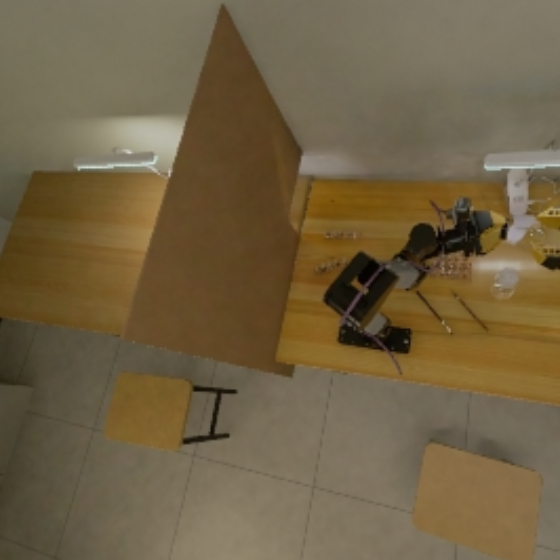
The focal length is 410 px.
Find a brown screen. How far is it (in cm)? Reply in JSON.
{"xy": [207, 287], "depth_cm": 80.8}
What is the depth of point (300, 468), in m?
1.805
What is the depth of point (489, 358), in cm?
104.9
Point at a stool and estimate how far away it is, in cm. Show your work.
Pixel: (485, 500)
Opposite edges: (466, 546), (491, 459)
Size in pixels = √((491 - 466)² + (546 - 459)²) = 91 px
True size ≈ 25.9 cm
Distance = focal length · true size / size in pixels = 410 · 25.9 / 91 = 116.7 cm
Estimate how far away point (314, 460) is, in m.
1.799
